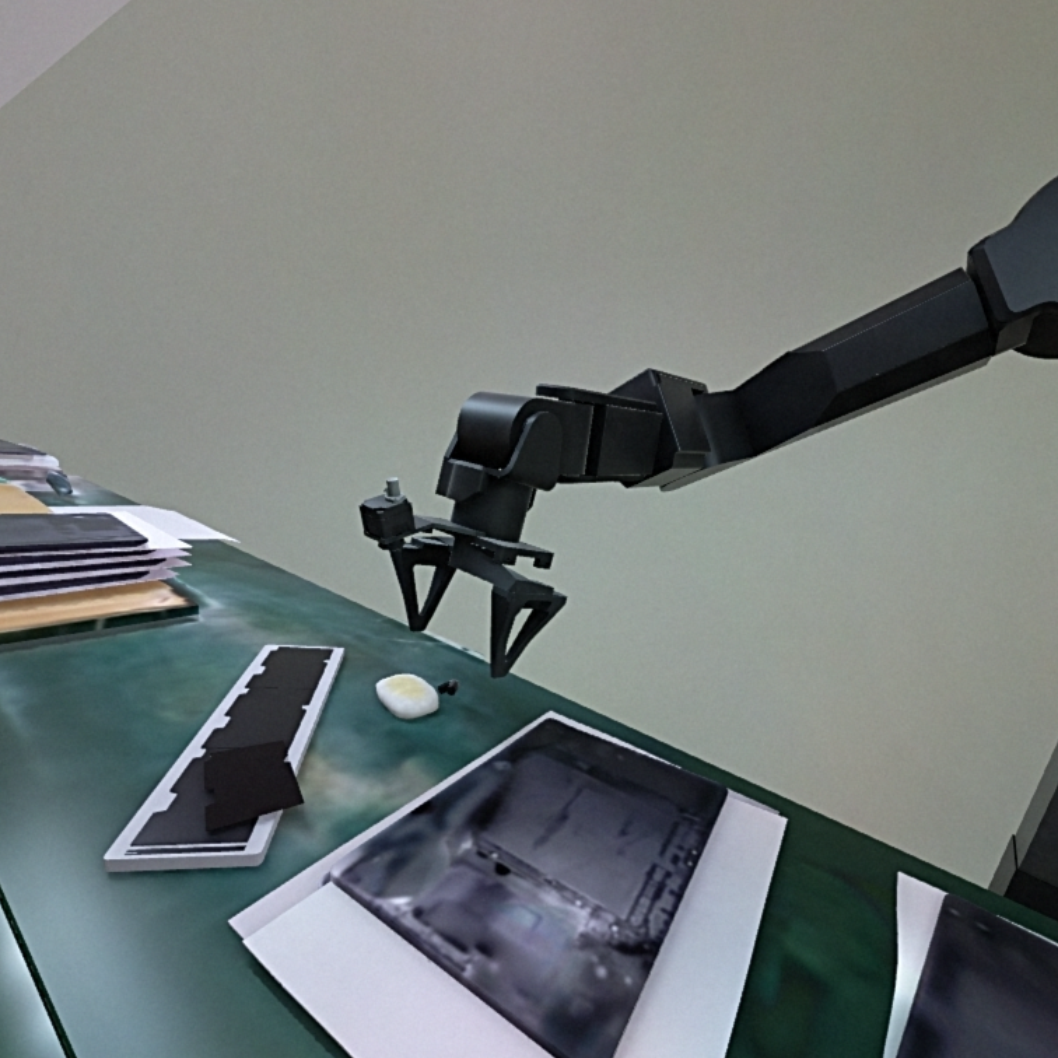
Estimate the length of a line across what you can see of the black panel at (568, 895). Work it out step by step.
Actual size ≈ 16.5 cm
Endpoints: (396, 820), (666, 938)
Size in pixels = √((666 − 396)² + (938 − 820)²) = 295 px
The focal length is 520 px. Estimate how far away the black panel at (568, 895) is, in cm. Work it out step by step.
Depth = focal length × actual size ÷ size in pixels = 520 × 16.5 ÷ 295 = 29.1 cm
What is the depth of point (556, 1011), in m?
0.22
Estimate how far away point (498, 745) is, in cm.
43.0
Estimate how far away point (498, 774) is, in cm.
37.2
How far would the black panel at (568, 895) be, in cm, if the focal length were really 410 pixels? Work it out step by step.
Depth = focal length × actual size ÷ size in pixels = 410 × 16.5 ÷ 295 = 22.9 cm
